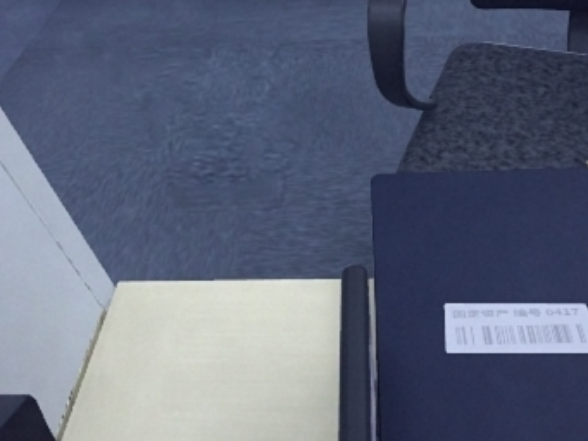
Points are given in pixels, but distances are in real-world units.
The distance of point (212, 228) from point (545, 362) is about 1.18 m.
The photo places point (71, 178) at a depth of 1.55 m.
Measured from the camera, point (218, 260) is 1.28 m away.
Measured from the camera, the farther of point (323, 267) and point (545, 362) is point (323, 267).
In camera coordinates, point (362, 104) has a depth of 1.64 m.
